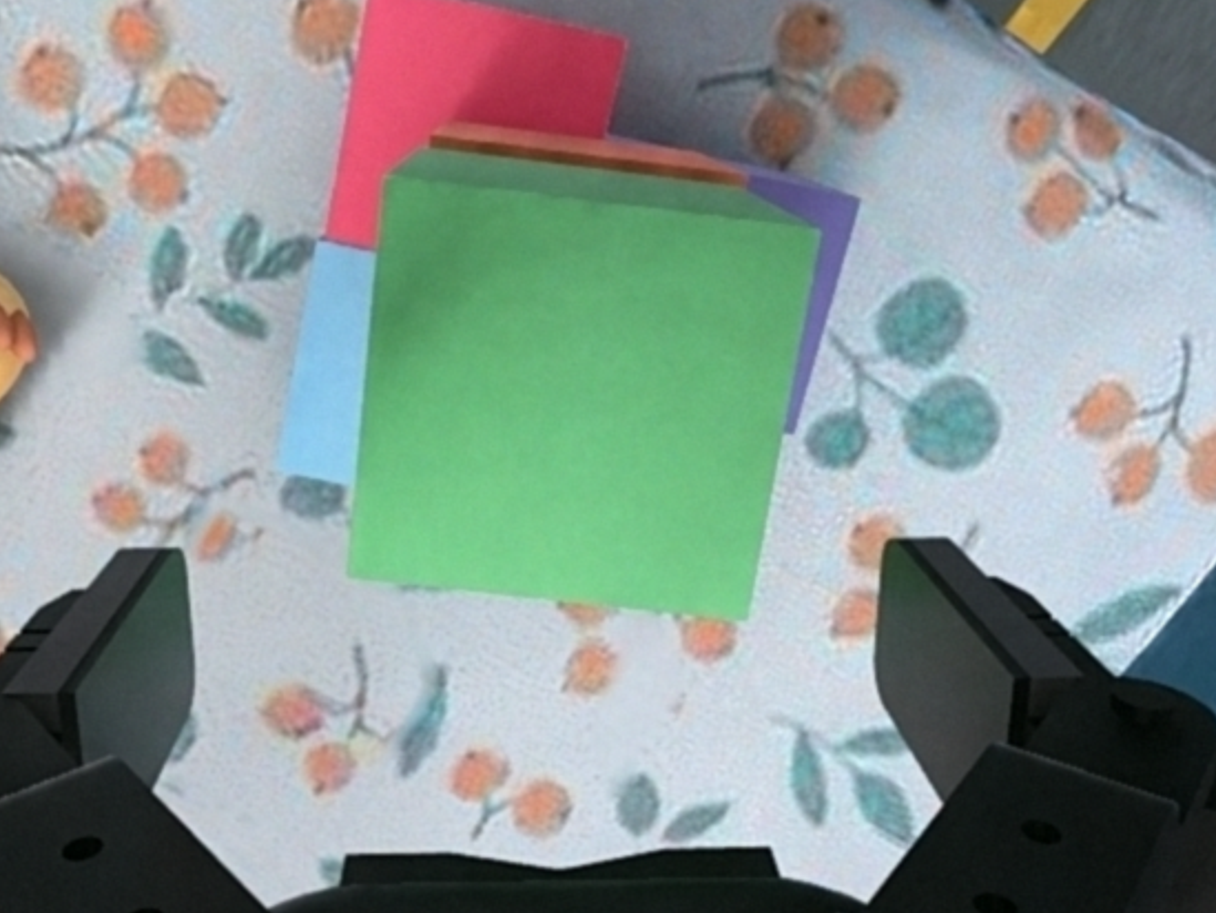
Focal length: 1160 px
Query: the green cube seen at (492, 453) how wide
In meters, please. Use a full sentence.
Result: A gripper closing on the green cube seen at (492, 453) needs an opening of about 0.071m.
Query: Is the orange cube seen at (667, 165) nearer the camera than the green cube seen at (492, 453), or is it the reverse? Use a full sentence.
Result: Measured from the camera, the closer of the orange cube seen at (667, 165) and the green cube seen at (492, 453) is the green cube.
